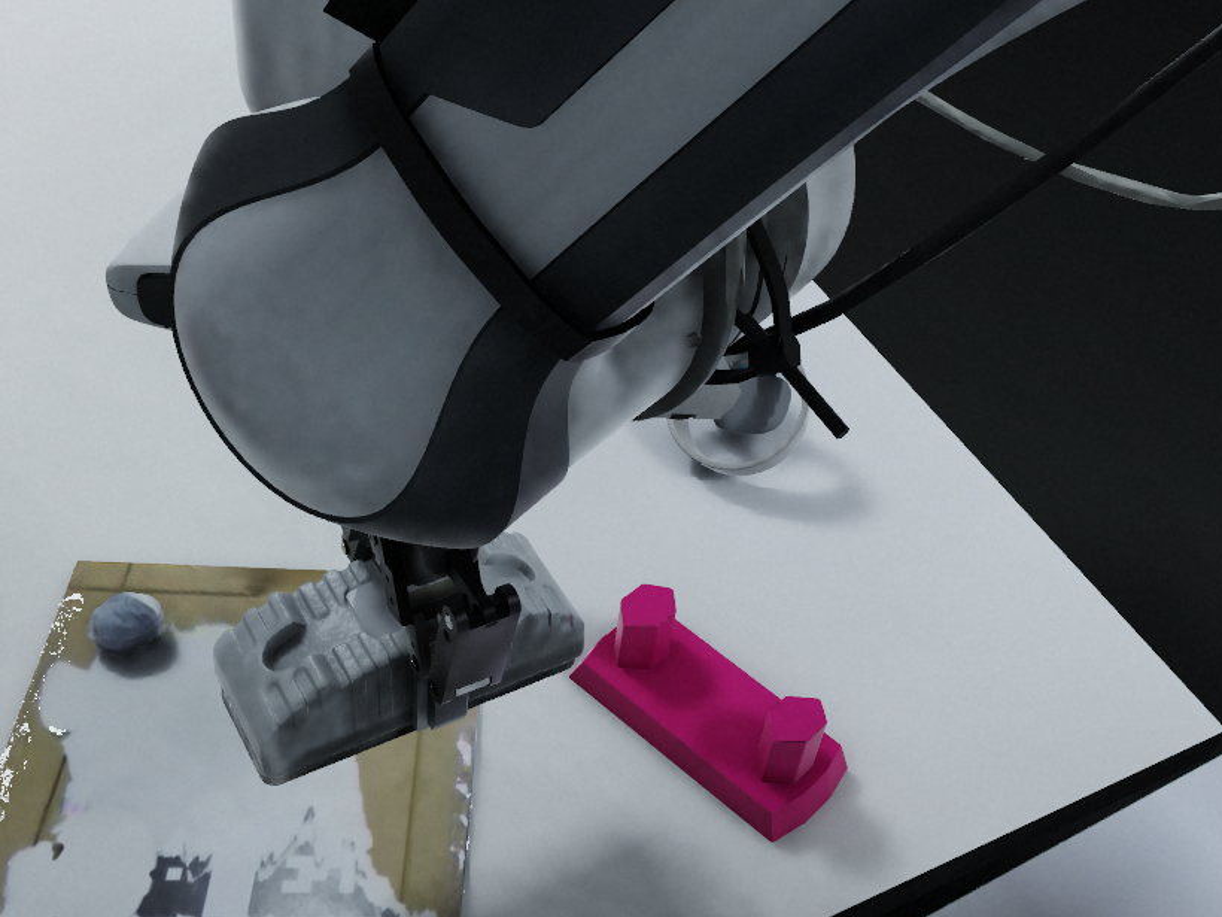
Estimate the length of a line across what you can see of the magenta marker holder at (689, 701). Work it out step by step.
True size ~ 13.7 cm
Edges: (617, 625), (829, 799)
Size in pixels = sqrt((829 - 617)**2 + (799 - 625)**2) = 274 px
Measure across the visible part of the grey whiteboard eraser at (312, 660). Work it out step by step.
True size ~ 7.1 cm
Edges: (286, 593), (351, 757)
Size in pixels = sqrt((351 - 286)**2 + (757 - 593)**2) = 176 px
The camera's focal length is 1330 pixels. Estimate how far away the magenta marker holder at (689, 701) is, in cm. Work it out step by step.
Distance from the camera = focal length * true size / size in pixels = 1330 * 13.7 / 274 = 66.5 cm
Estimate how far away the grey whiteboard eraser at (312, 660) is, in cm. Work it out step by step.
Distance from the camera = focal length * true size / size in pixels = 1330 * 7.1 / 176 = 53.7 cm
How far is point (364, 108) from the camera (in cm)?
22.9
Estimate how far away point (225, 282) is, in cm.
25.8
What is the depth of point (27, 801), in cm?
59.1
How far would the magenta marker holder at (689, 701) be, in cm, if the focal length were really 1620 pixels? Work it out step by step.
Distance from the camera = focal length * true size / size in pixels = 1620 * 13.7 / 274 = 81.0 cm
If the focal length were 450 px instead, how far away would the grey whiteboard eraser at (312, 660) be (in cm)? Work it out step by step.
Distance from the camera = focal length * true size / size in pixels = 450 * 7.1 / 176 = 18.2 cm
